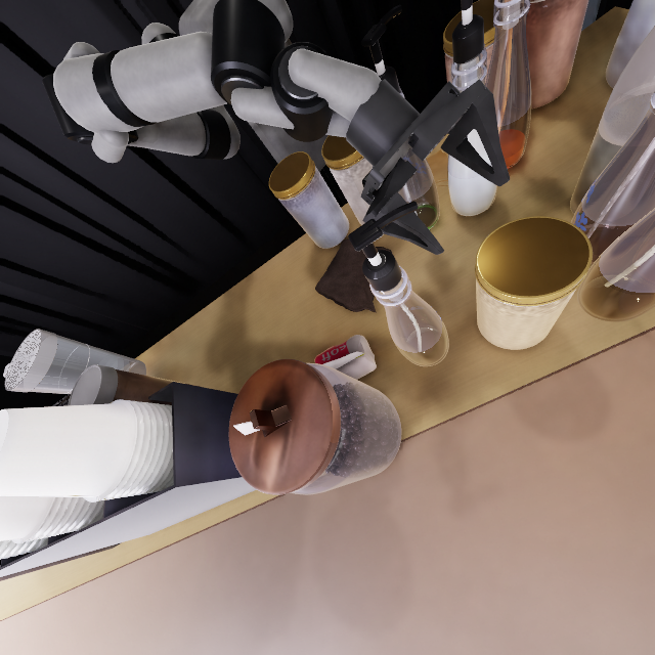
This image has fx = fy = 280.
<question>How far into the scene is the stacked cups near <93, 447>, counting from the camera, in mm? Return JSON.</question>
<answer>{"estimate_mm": 233}</answer>
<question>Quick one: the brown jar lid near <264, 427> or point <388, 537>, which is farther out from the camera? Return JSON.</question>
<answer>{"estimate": "point <388, 537>"}</answer>
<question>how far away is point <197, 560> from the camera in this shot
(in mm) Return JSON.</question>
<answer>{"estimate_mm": 502}</answer>
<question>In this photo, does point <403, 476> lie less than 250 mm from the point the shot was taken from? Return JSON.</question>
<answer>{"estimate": false}</answer>
